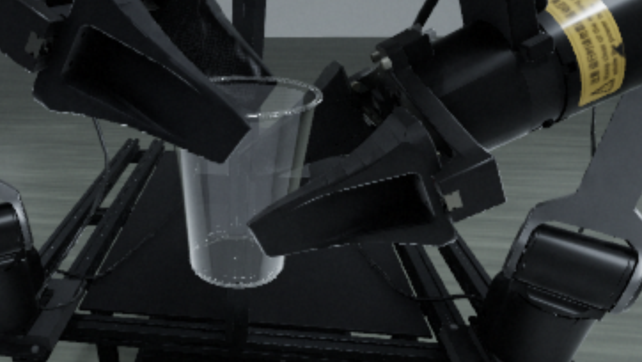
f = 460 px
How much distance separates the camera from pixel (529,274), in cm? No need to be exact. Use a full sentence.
From where the picture was taken, pixel (529,274) is about 50 centimeters away.

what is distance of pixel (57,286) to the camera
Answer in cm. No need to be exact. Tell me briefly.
Pixel (57,286) has a depth from the camera of 55 centimeters.

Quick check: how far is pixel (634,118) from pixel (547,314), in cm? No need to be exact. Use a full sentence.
Pixel (547,314) lies at a distance from pixel (634,118) of about 18 centimeters.

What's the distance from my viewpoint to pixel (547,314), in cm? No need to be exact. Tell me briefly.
The picture puts pixel (547,314) at a depth of 50 centimeters.

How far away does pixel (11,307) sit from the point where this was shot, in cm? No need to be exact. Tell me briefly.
Pixel (11,307) has a depth from the camera of 45 centimeters.

